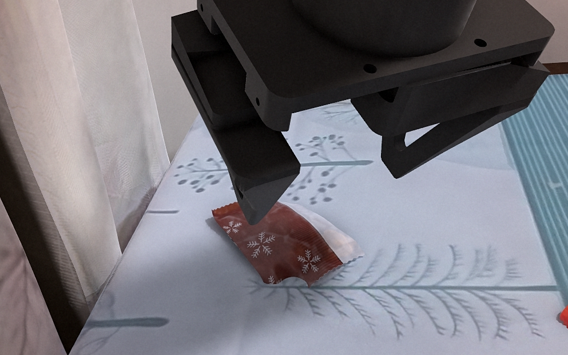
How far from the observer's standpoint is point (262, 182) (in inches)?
6.57

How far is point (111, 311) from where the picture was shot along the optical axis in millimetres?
285

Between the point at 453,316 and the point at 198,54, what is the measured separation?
0.17 metres

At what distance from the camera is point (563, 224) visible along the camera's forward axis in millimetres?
301

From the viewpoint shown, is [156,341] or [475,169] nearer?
[156,341]

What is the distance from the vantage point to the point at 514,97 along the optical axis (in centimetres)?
19.7

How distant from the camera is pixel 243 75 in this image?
182 millimetres

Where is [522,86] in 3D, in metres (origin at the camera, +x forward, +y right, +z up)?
(0.196, 0.084, 0.032)

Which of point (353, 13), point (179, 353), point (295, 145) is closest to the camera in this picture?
point (353, 13)

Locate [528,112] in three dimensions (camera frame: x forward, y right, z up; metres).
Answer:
(0.407, 0.179, 0.047)

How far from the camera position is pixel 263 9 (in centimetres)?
16.8

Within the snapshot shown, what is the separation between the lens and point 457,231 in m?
0.31

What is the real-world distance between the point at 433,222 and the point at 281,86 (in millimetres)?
194

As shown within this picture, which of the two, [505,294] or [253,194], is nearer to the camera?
[253,194]

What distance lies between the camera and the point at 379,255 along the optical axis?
298 mm

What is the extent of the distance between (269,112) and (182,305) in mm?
163

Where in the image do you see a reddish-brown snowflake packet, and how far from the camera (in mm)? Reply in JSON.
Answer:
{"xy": [319, 248], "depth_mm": 300}

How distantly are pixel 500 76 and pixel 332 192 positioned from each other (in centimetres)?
17.4
